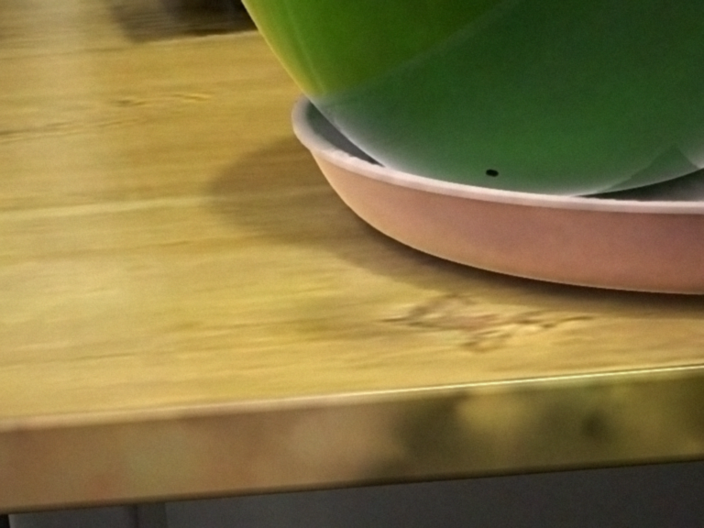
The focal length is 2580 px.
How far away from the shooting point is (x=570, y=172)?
54.1cm

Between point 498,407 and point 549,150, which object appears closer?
point 498,407

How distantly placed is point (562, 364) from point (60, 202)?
7.53 inches

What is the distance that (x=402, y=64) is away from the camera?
20.69 inches

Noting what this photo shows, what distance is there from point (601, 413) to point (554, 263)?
48mm

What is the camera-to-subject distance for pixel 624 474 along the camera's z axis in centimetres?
128.3

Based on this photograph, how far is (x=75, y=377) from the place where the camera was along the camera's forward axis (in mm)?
477

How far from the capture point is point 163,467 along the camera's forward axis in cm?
45.8

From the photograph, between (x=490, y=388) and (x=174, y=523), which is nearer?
(x=490, y=388)

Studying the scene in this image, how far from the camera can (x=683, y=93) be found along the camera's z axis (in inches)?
20.72

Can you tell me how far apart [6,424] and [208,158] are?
0.643ft

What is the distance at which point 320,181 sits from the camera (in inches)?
23.93

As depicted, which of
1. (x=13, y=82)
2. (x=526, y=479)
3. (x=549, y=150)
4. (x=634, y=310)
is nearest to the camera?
(x=634, y=310)

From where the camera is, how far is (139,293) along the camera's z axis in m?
0.528

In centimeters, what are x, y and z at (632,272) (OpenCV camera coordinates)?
(5.2, 0.2, 48.4)

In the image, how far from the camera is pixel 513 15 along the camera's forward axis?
50.9 centimetres

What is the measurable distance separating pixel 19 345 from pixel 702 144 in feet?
0.494

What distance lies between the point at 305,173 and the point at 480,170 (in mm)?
82

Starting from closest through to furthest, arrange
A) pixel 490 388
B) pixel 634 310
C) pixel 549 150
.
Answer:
pixel 490 388
pixel 634 310
pixel 549 150

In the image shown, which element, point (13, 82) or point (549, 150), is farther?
point (13, 82)

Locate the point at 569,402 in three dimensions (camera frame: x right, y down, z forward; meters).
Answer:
(0.038, 0.024, 0.452)

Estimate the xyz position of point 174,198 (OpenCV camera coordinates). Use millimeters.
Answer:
(-42, -15, 605)

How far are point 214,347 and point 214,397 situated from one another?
30 mm
